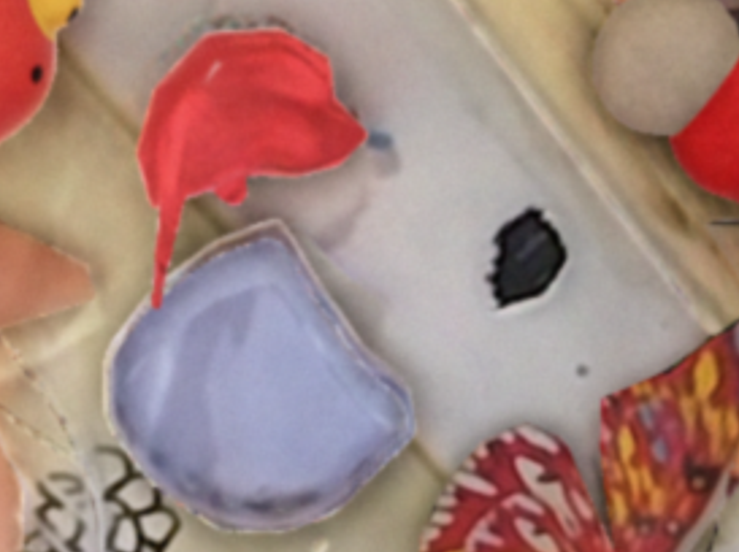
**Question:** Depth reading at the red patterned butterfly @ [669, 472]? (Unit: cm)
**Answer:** 42.5 centimetres.

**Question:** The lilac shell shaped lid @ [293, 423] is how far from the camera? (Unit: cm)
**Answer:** 41.7 centimetres.

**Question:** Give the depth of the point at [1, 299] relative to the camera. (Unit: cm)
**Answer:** 39.5 centimetres.

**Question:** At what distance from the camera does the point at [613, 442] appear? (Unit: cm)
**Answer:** 42.2 centimetres.

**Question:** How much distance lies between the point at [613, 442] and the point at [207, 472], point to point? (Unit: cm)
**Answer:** 12.4 centimetres.

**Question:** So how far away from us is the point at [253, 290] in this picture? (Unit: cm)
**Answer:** 40.4 centimetres.

